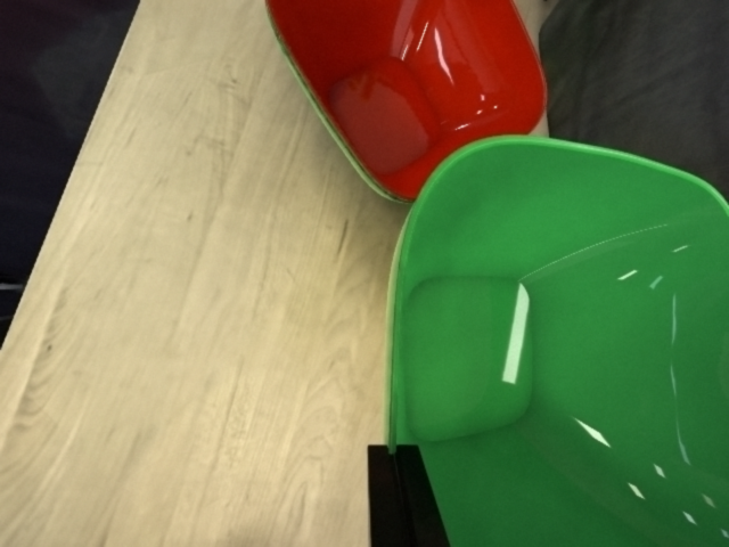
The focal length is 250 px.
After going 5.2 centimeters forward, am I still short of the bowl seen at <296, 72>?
yes
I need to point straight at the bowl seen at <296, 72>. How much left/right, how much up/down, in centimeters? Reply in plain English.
The alignment correction needed for the bowl seen at <296, 72> in the gripper's frame is 5.3 centimeters left and 19.4 centimeters up.
